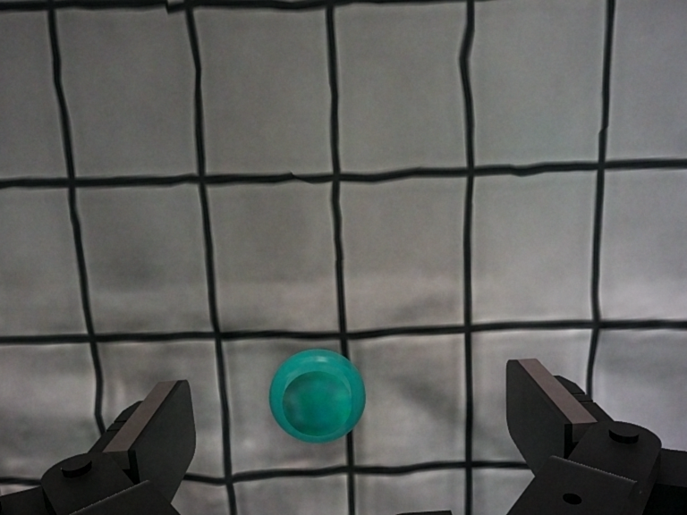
what is distance of the teal round disc at pixel (307, 387) to the camera
Report lengths in cm. Leave out the unit.
15.3
What's the distance to the spot at pixel (592, 451) from the camera position, in cm? Leave out the unit.
9.3
What is the distance between the teal round disc at pixel (307, 387) and the spot at pixel (38, 491), measured point to point, in cm? Leave out the unit.
7.1
Which of the spot at pixel (305, 396) or the spot at pixel (38, 491) is the shorter distance from the camera?
spot at pixel (38, 491)
Depth reading at the spot at pixel (556, 412), in cm? Leave out the unit.
10.9
What is the depth value of the spot at pixel (614, 455), in cm? Leave out the unit.
9.1
